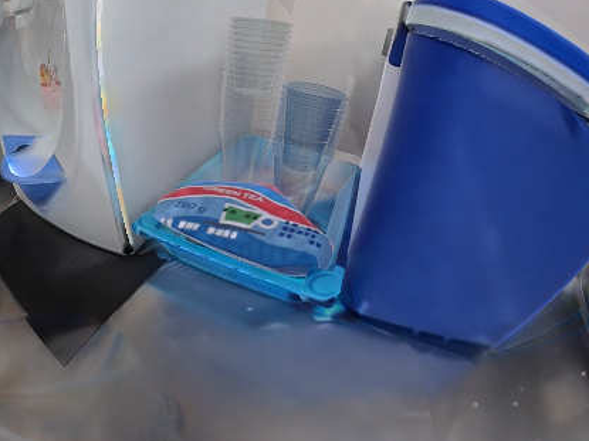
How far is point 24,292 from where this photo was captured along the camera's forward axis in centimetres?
19.0

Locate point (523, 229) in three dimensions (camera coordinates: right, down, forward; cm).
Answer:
(15.0, 0.4, 14.2)

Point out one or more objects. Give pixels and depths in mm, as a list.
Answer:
- blue cooler box (477, 223): 155 mm
- black slab (65, 271): 226 mm
- blue drip tray (4, 168): 204 mm

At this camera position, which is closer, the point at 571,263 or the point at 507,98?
the point at 507,98

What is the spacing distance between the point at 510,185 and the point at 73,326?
35.2cm

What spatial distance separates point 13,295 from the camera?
0.182 metres

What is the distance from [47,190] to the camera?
0.691ft

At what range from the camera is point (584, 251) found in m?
0.126

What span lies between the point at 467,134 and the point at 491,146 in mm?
16

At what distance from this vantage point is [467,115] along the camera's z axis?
12.4cm

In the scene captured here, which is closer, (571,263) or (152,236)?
(571,263)

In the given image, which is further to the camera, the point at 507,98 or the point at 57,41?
the point at 57,41

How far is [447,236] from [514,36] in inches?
5.15

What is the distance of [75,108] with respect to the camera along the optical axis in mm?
162

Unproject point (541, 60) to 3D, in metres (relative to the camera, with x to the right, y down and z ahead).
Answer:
(0.122, -0.082, 0.085)

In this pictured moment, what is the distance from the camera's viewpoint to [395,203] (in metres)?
0.178

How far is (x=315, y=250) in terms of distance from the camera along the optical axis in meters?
0.239

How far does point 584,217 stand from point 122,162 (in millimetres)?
353
